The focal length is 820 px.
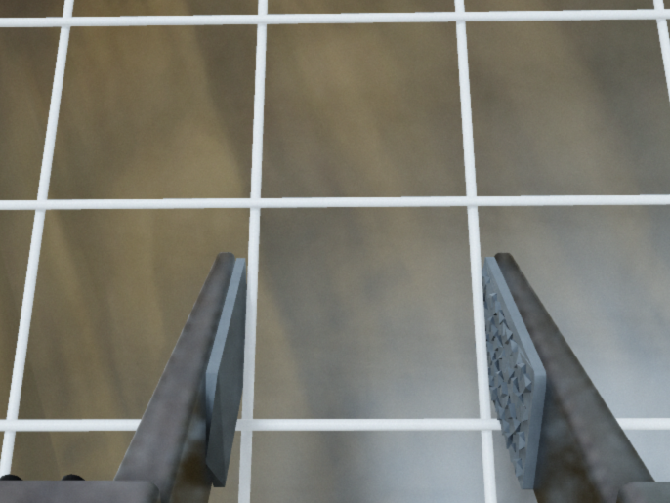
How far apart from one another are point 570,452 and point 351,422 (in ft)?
0.18

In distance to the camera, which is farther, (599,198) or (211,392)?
(599,198)

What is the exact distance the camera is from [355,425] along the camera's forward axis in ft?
0.55

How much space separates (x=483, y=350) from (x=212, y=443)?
0.06m

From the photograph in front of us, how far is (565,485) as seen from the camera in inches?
5.03

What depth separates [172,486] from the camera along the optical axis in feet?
0.37

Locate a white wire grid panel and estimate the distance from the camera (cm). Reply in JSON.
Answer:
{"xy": [480, 334], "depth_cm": 17.6}

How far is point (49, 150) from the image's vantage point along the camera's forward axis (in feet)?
0.64

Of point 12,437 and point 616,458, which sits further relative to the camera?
point 12,437

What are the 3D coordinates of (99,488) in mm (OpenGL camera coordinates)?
(-29, -29, -102)

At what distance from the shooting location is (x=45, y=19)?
20.4 centimetres

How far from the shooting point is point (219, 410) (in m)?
0.14

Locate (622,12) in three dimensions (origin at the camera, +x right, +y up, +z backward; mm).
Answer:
(71, 59, -201)

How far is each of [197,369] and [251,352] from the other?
0.126 ft

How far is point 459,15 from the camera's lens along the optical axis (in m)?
0.20

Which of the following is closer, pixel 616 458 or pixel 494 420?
pixel 616 458

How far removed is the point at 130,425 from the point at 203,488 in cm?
3.6

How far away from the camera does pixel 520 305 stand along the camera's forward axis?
0.16 m
